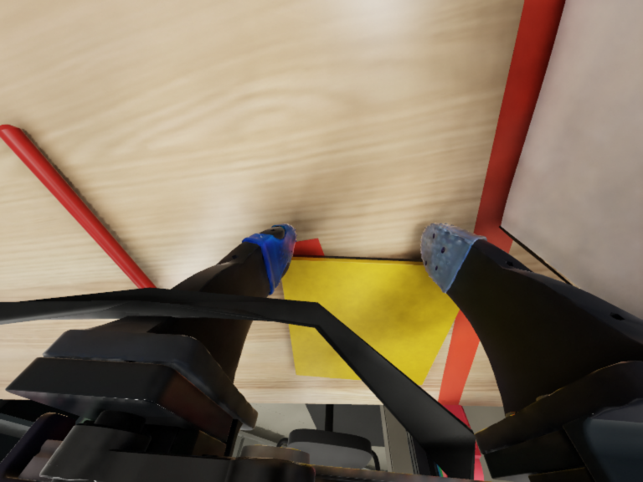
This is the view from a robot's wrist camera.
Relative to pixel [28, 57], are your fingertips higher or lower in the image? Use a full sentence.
In the image, the fingertips appear lower than pixel [28, 57].

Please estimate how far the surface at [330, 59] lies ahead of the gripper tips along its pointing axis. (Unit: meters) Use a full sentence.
Ignoring sideways offset, the surface at [330, 59] is ahead of the fingertips along the tool axis by 0.010 m.

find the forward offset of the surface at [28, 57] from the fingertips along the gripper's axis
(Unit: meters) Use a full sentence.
Ignoring sideways offset, the surface at [28, 57] is ahead of the fingertips along the tool axis by 0.011 m.

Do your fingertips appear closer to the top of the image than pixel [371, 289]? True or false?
True.

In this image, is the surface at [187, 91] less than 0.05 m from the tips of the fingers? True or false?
false

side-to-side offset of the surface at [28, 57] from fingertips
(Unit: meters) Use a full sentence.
The TCP must translate sideways to align with the surface at [28, 57], by 0.139 m left.

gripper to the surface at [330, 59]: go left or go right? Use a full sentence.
To reach the surface at [330, 59], the hand has to go left.

